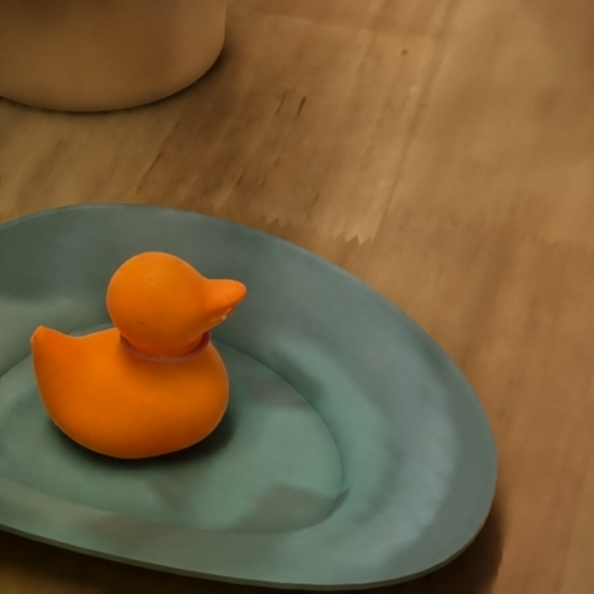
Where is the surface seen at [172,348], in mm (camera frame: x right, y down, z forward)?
(-30, 12, 473)

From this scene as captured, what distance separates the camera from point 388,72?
0.633 meters

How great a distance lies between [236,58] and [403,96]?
56mm

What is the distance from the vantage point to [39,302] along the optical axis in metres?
0.520

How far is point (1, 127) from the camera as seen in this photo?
1.967ft

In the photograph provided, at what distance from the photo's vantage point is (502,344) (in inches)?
21.07

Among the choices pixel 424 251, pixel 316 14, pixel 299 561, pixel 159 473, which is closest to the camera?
pixel 299 561

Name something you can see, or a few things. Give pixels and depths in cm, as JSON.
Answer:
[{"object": "orange duck toy", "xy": [166, 344], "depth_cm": 47.0}]

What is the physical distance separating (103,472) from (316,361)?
0.064 meters

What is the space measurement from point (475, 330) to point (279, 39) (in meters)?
0.152

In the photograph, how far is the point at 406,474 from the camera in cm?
47.4

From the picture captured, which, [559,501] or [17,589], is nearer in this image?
[17,589]

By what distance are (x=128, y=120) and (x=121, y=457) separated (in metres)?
0.154

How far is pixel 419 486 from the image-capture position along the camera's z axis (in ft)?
1.538

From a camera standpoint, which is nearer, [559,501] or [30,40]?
[559,501]

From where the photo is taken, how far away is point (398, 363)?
49.9 cm

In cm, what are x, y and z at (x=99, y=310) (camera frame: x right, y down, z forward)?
(-5.3, 0.4, 52.7)

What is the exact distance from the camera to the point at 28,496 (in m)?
0.464
